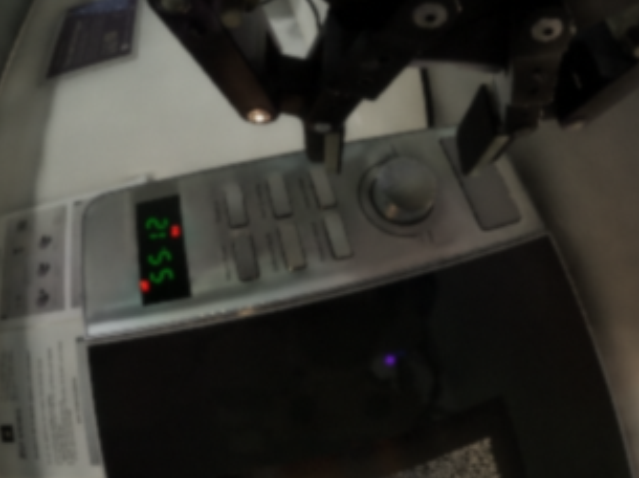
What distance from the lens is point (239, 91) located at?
0.099 m

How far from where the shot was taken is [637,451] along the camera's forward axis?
150mm

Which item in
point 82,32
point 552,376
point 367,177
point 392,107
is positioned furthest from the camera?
point 82,32

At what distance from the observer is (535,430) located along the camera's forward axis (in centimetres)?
15.4

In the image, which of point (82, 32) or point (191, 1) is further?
point (82, 32)

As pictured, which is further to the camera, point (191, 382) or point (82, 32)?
point (82, 32)

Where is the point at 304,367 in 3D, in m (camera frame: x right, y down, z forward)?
(-0.006, 0.054, 0.165)

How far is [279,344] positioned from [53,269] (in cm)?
48.5

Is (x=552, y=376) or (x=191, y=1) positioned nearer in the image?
(x=191, y=1)

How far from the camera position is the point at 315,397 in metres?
0.160

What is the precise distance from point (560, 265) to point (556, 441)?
8.9cm

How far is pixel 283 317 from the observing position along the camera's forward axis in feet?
0.568

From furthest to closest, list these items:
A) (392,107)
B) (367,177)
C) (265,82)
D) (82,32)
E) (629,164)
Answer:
(82,32), (392,107), (367,177), (629,164), (265,82)

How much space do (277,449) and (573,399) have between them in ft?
0.452

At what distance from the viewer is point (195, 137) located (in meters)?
0.596

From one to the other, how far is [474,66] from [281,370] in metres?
0.134

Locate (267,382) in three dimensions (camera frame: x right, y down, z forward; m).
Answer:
(-0.021, 0.060, 0.161)

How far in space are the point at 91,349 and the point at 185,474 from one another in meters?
0.070

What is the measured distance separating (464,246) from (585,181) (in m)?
0.072

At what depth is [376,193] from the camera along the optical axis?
0.637 ft

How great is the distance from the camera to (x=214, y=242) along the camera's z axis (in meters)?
0.188

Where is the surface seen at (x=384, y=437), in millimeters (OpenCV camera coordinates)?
(27, 82, 154)

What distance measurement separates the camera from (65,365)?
43.9 centimetres
